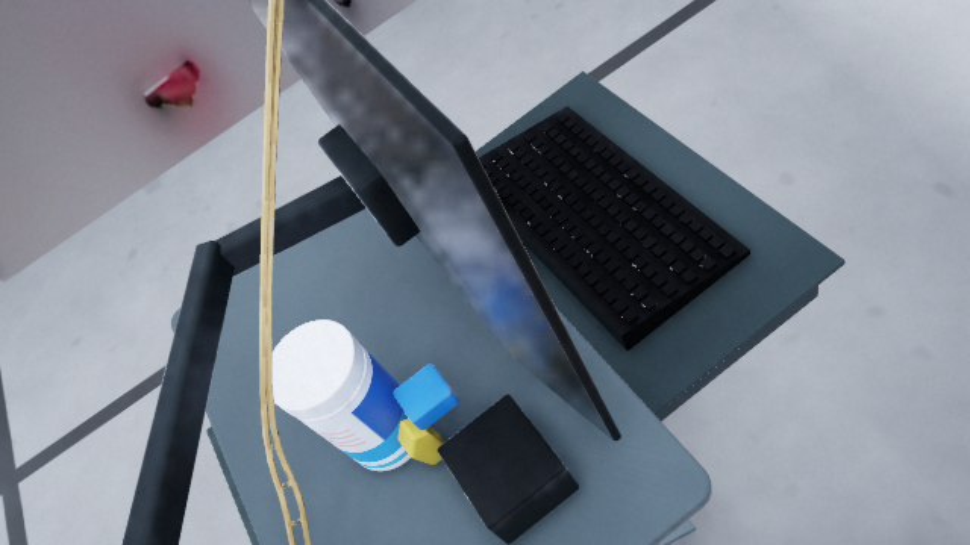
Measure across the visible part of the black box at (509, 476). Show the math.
Physical size: about 12.5 cm
Endpoints: (469, 424), (542, 518)
Size in pixels = sqrt((542 - 469)^2 + (518 - 424)^2) = 119 px
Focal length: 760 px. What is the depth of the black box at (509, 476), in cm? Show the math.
Distance from the camera = focal length * physical size / size in pixels = 760 * 12.5 / 119 = 79.8 cm
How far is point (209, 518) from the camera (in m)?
2.031
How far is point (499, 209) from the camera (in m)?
0.492
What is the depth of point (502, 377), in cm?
92.4
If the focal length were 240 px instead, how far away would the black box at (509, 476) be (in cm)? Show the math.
Distance from the camera = focal length * physical size / size in pixels = 240 * 12.5 / 119 = 25.2 cm
